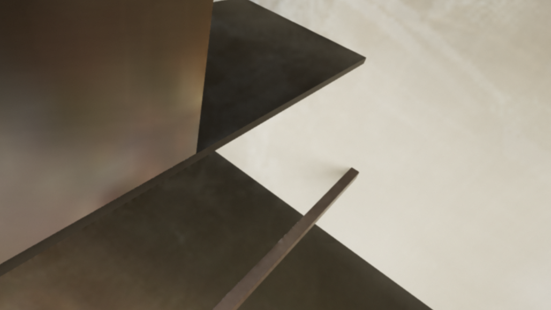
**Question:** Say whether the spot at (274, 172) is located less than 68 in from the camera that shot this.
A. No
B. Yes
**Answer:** B. Yes

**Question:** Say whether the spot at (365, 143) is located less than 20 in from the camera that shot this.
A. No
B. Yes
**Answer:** A. No

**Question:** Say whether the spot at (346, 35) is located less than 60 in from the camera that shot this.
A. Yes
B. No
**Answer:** A. Yes

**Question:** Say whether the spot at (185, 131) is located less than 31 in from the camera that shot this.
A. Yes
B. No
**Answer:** A. Yes

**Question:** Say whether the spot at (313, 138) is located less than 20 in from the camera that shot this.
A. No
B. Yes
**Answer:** A. No

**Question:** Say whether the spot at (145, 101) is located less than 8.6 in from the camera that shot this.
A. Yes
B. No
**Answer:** B. No

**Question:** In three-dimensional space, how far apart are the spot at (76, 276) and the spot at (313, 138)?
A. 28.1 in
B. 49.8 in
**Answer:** A. 28.1 in

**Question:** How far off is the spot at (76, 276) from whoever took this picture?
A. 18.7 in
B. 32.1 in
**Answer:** B. 32.1 in

